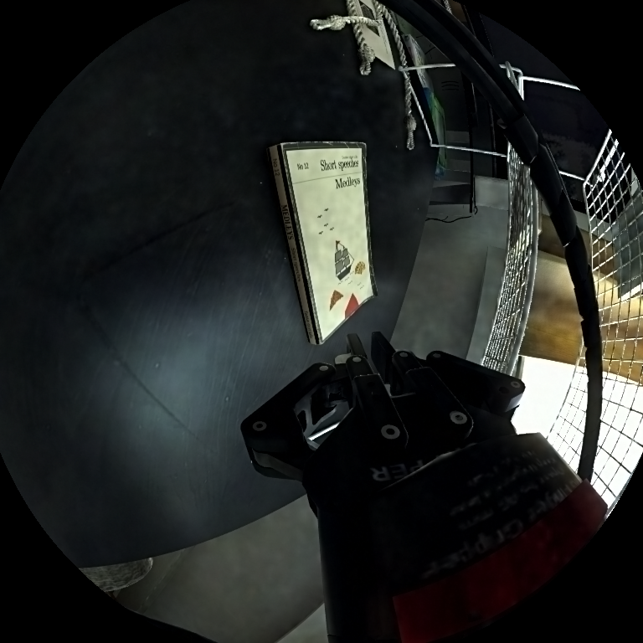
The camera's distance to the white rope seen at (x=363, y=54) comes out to 15 cm.
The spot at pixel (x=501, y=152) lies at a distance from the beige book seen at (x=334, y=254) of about 93 cm.
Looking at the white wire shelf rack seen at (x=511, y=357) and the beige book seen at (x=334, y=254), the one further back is the beige book.
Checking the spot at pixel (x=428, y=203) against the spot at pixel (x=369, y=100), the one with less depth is the spot at pixel (x=369, y=100).
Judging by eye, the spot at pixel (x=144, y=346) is 11 cm from the camera.
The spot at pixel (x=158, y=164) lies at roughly 9 cm from the camera.
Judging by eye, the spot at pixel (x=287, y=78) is 12 cm from the camera.
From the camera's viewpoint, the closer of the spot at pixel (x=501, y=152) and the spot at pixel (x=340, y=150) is the spot at pixel (x=340, y=150).
